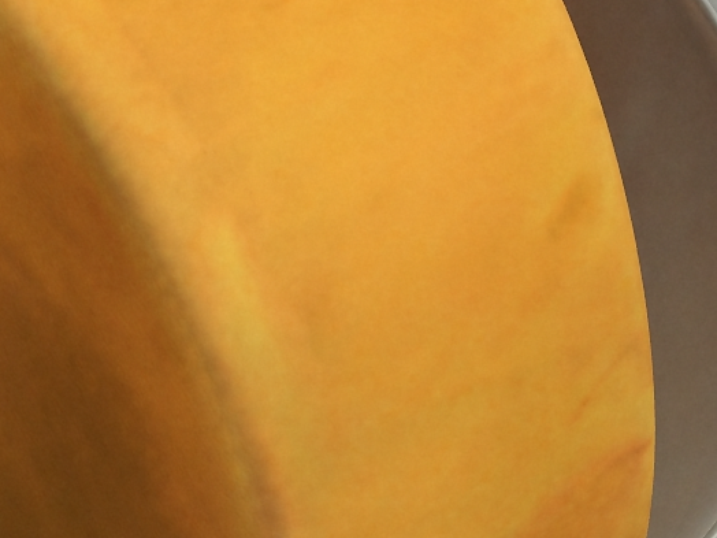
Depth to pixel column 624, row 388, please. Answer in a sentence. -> From the lens, pixel column 624, row 388 is about 0.431 metres away.
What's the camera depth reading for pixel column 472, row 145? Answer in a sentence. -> In camera coordinates, pixel column 472, row 145 has a depth of 0.418 metres.
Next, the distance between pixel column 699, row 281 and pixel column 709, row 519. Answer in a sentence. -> Pixel column 699, row 281 and pixel column 709, row 519 sit about 0.041 metres from each other.
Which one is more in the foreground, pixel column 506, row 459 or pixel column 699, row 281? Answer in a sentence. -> Out of pixel column 506, row 459 and pixel column 699, row 281, closest to the camera is pixel column 506, row 459.
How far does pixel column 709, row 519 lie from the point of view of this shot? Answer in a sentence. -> Looking through the camera, pixel column 709, row 519 is about 0.471 metres away.
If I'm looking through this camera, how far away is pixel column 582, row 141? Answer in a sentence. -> The camera sees pixel column 582, row 141 at a depth of 0.422 metres.
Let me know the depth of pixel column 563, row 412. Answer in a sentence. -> Seen from the camera, pixel column 563, row 412 lies at a depth of 0.428 metres.
